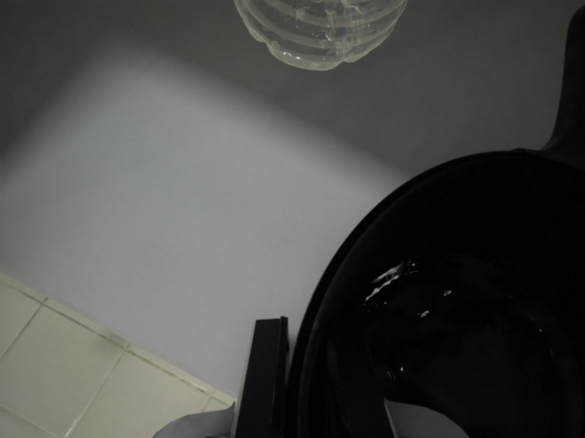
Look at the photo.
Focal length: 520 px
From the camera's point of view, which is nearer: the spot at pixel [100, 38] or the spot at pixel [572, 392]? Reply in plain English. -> The spot at pixel [572, 392] is nearer.
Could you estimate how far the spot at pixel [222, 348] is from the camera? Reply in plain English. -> 0.149 metres from the camera.
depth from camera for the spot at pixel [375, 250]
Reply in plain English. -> 0.116 metres or so.
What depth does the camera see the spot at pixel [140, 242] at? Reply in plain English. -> The depth is 0.158 metres.
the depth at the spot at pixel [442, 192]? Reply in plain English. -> Roughly 0.112 metres from the viewpoint.
